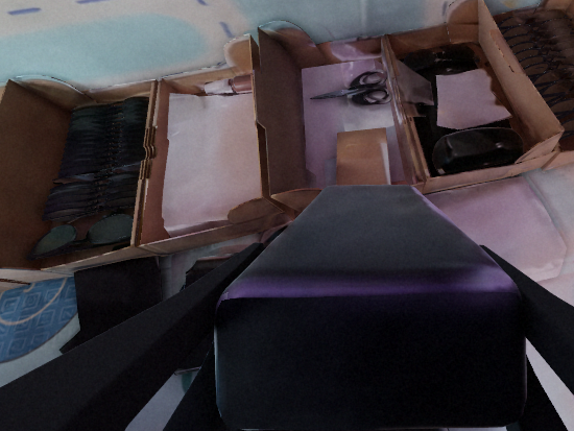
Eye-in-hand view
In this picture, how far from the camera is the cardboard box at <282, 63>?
around 45.8 cm

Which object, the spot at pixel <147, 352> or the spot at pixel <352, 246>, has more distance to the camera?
the spot at pixel <352, 246>

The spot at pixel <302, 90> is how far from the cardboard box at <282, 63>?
around 5.2 cm

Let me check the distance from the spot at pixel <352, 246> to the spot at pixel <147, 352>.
around 5.5 cm

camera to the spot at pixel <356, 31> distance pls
around 44.9 cm

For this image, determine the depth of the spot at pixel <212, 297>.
around 8.7 cm

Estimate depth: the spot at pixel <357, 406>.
around 8.2 cm

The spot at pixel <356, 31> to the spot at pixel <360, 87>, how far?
around 9.6 cm

